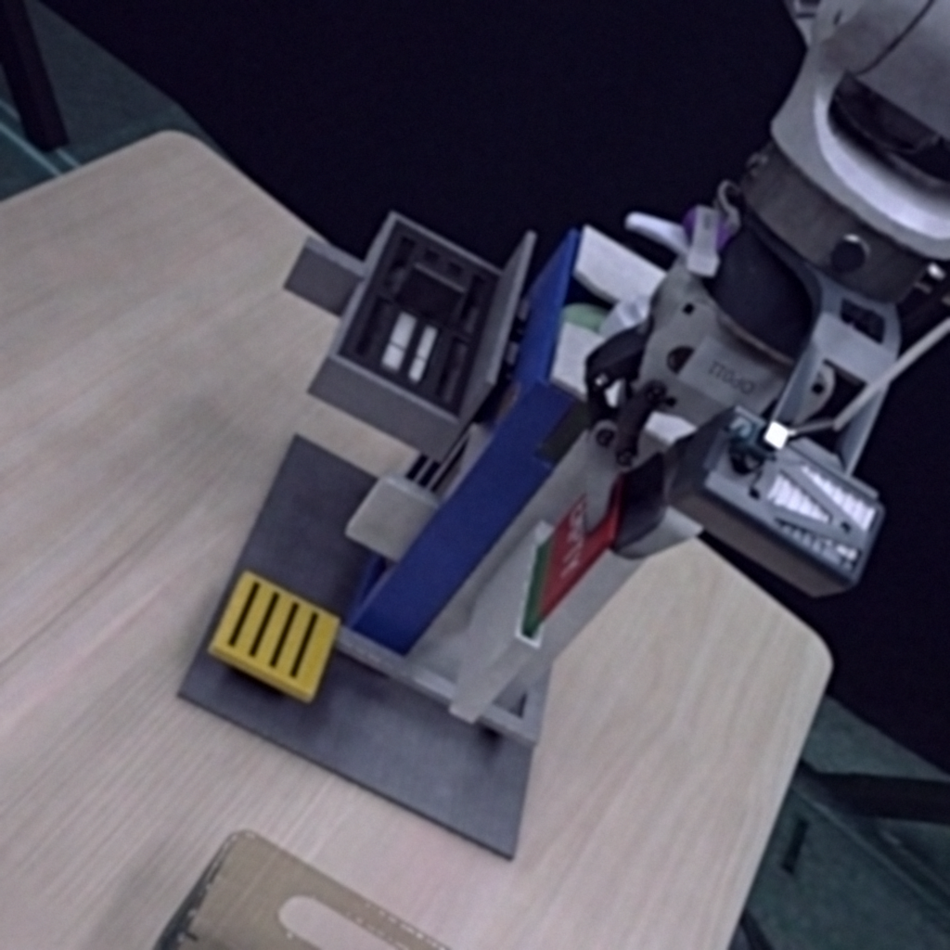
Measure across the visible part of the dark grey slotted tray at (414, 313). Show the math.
True size ≈ 6.3 cm
Opposite edges: (364, 292), (480, 342)
Apparent size = sqrt((480 - 364)^2 + (342 - 292)^2) = 126 px
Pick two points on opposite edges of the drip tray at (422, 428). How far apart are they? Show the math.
True size ≈ 11.6 cm
Opposite edges: (299, 252), (513, 362)
Apparent size = sqrt((513 - 299)^2 + (362 - 252)^2) = 241 px
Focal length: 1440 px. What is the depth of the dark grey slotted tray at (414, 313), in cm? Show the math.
Depth = focal length * true size / apparent size = 1440 * 6.3 / 126 = 72.0 cm
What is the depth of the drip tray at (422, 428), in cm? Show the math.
Depth = focal length * true size / apparent size = 1440 * 11.6 / 241 = 69.3 cm
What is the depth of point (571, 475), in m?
0.67
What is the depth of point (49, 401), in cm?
78.8
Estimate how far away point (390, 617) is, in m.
0.74
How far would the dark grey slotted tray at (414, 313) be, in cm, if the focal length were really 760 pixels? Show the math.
Depth = focal length * true size / apparent size = 760 * 6.3 / 126 = 38.0 cm
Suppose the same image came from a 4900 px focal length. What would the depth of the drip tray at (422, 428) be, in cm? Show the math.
Depth = focal length * true size / apparent size = 4900 * 11.6 / 241 = 235.9 cm
